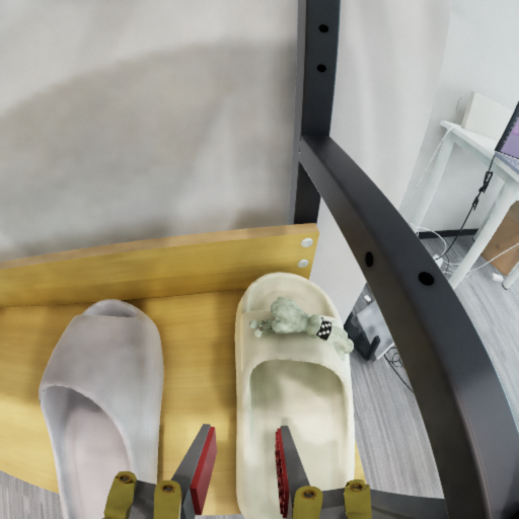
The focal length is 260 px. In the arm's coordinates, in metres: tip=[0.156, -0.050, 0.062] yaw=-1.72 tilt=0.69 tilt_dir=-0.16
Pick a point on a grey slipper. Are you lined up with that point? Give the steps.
Grey slipper: pixel (126, 361)
Where the gripper would land, going straight down: (247, 445)
Offset right in the picture ≈ -0.100 m
Offset up in the picture ≈ 0.055 m
Picture right, in the arm's axes = (cos(yaw), sin(yaw)) = (cos(-1.72), sin(-1.72)) = (-0.149, -0.989)
Picture up, in the arm's axes = (-sin(yaw), cos(yaw)) = (0.989, -0.149)
Move = offset right × picture right + offset up × picture up = -0.100 × (-0.149, -0.989) + 0.055 × (0.989, -0.149) = (0.069, 0.091) m
Goal = tip + move = (0.156, -0.050) + (0.069, 0.091) = (0.225, 0.041) m
Length of the move = √(0.069² + 0.091²) = 0.114 m
Lined up (within 0.02 m)? 0.114 ≥ 0.02, so no
